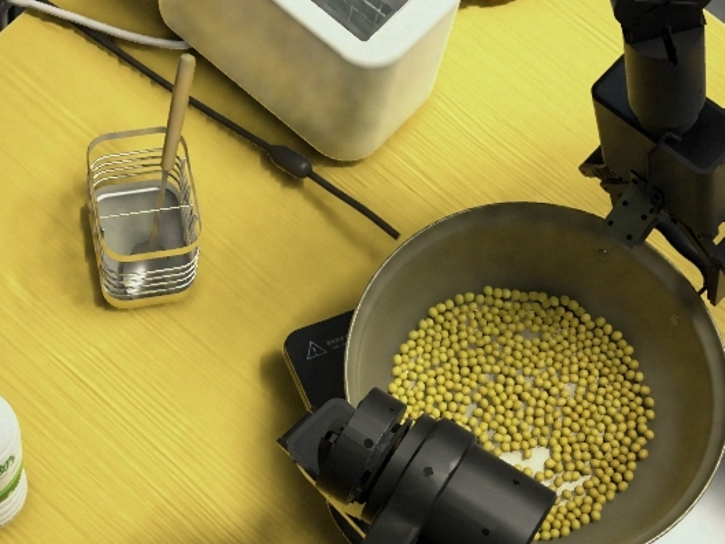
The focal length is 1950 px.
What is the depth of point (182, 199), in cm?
147.3
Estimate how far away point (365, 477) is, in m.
0.93
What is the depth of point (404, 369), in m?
1.40
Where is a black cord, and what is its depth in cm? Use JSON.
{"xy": [291, 158], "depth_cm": 150.3}
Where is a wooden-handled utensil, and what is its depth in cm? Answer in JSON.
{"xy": [170, 150], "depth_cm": 141.6}
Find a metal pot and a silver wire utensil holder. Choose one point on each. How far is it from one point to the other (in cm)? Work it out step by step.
Metal pot: at (640, 307), depth ≈ 140.9 cm
Silver wire utensil holder: at (121, 208), depth ≈ 149.4 cm
Offset across the image ≈ 38.9 cm
Depth offset = 149.4 - 140.9 = 8.5 cm
Total distance = √(offset across the image² + depth offset²) = √(38.9² + 8.5²) = 39.8 cm
